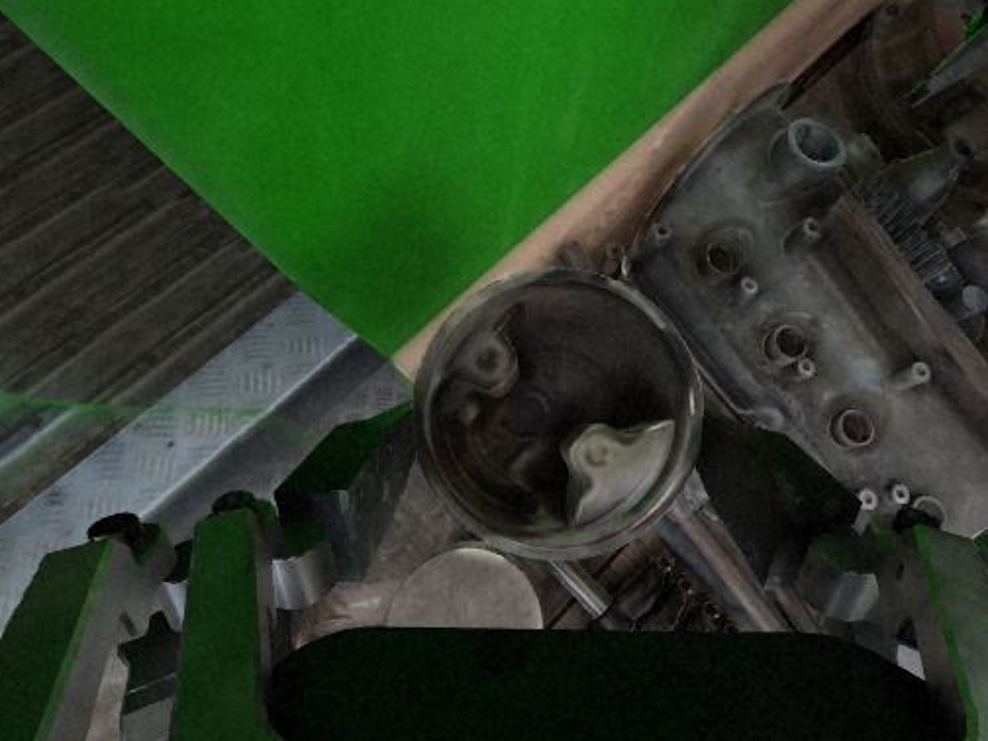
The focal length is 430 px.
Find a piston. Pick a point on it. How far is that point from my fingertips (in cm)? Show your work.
Where the fingertips would meet: pixel (553, 403), depth ≈ 13.6 cm
Piston: pixel (555, 469), depth ≈ 16.7 cm
Forward = object depth - fingertip depth = 16.7 - 13.6 = 3.1 cm
Right of the fingertips ≈ 0.2 cm
Down from the fingertips ≈ 2.5 cm
Straight-line distance = sqrt(forward^2 + right^2 + down^2) = sqrt(3.1^2 + 0.2^2 + 2.5^2) = 4.0 cm
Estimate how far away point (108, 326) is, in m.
0.421
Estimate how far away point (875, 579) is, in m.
0.066
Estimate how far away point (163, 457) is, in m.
0.378
